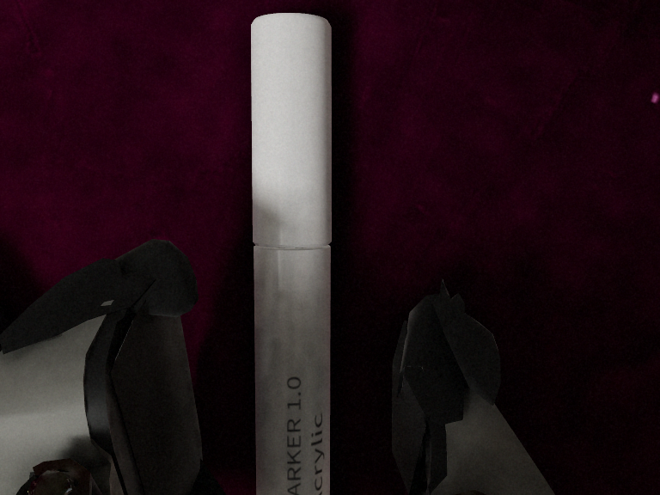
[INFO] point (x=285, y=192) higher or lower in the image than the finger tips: higher
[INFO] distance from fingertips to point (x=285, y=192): 2.6 centimeters
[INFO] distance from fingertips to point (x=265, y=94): 4.4 centimeters
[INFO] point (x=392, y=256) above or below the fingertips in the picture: above
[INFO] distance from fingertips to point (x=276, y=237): 1.8 centimeters
